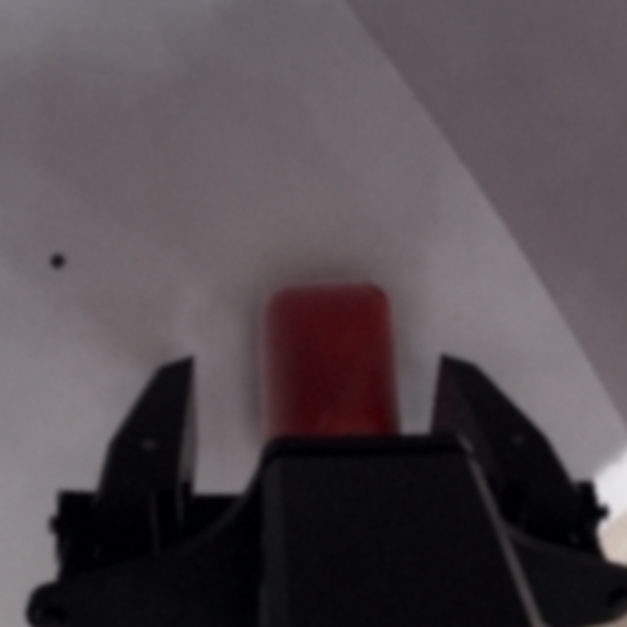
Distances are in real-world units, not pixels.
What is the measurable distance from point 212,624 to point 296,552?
4.1 cm

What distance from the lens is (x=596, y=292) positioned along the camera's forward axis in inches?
7.17

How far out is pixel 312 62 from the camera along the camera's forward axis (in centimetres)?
21.2

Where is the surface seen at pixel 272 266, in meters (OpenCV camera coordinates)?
(-0.011, -0.012, 0.202)

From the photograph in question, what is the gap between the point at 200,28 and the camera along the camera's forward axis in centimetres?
21.2

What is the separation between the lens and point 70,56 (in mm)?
207

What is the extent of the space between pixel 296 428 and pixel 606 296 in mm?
82

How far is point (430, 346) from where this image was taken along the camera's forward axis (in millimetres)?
201

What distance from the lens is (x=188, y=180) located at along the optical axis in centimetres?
20.4

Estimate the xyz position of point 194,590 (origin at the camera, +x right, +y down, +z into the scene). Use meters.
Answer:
(-0.017, 0.041, 0.108)

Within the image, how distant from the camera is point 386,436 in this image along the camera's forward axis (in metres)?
0.10

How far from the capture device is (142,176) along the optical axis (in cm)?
20.3

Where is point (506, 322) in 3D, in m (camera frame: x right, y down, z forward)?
(0.053, 0.003, 0.204)

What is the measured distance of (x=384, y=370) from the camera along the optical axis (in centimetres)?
17.3
